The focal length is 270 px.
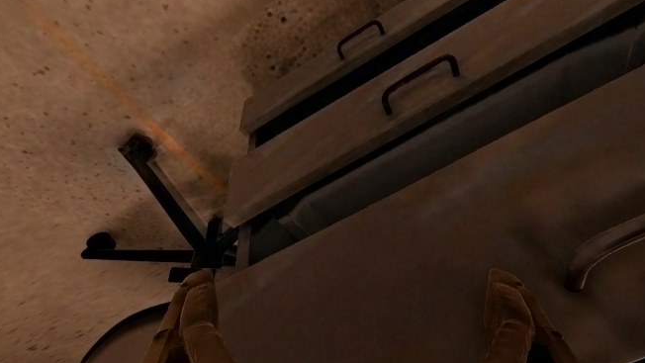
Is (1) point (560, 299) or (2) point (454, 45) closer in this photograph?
(1) point (560, 299)

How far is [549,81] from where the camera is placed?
417 mm

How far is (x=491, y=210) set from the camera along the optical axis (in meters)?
0.165

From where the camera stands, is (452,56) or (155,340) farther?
(452,56)

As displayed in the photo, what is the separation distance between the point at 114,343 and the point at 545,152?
80.1 centimetres

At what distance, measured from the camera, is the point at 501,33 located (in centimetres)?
31.0

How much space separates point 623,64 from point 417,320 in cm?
44.9

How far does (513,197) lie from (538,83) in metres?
0.390

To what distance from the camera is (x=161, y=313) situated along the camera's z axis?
1.939ft

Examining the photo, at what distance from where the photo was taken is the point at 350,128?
0.344m

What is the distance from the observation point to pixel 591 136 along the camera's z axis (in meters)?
0.160

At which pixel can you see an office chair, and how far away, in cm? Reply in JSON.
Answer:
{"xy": [134, 151], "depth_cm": 71.5}

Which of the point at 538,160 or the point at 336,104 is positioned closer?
the point at 538,160

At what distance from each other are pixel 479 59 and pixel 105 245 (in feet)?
3.788

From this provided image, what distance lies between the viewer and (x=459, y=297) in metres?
0.144

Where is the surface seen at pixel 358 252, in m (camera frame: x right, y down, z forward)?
(0.028, 0.052, 0.197)

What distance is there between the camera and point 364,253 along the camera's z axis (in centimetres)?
19.3

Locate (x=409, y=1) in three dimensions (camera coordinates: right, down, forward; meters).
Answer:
(0.186, -0.381, 0.544)
